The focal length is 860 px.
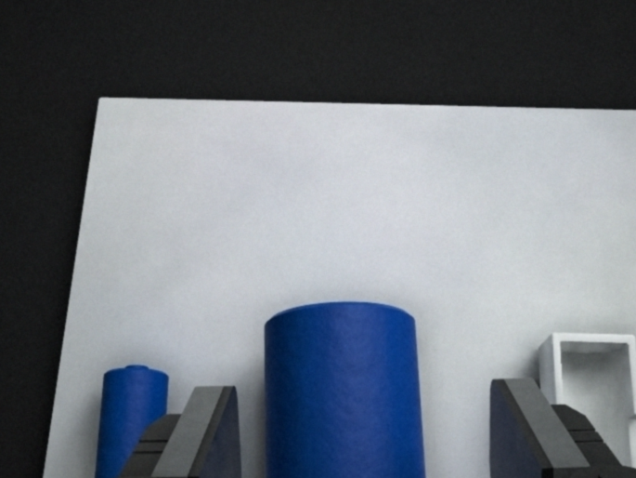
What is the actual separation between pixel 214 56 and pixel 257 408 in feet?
0.324

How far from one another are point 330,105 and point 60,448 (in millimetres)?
107

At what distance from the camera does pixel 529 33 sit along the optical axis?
0.777 feet

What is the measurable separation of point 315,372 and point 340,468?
0.019m

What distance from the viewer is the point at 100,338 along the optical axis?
20.4 cm

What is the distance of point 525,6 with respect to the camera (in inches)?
9.44

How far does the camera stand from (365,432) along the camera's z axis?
163 mm

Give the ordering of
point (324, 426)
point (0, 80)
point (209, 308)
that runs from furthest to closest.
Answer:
point (0, 80) > point (209, 308) > point (324, 426)

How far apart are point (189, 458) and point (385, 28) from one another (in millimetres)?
152

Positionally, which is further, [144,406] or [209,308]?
[209,308]

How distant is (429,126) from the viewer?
0.221 m

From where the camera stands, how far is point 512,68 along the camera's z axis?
0.233 m

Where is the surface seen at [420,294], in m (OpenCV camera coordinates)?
(0.025, 0.013, 0.206)

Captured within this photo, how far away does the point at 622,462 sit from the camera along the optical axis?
0.608 feet

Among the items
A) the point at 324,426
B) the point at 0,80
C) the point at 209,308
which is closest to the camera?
the point at 324,426

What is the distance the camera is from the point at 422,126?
0.725 feet

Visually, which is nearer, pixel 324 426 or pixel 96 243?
pixel 324 426

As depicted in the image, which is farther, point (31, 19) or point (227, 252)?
point (31, 19)

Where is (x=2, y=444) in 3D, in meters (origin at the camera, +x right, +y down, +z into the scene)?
(-0.074, 0.048, 0.203)

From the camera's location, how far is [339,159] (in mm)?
219

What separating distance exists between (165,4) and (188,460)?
0.520ft

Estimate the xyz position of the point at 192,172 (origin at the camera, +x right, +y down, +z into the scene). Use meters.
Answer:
(-0.032, -0.017, 0.218)

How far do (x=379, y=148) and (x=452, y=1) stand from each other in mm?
54
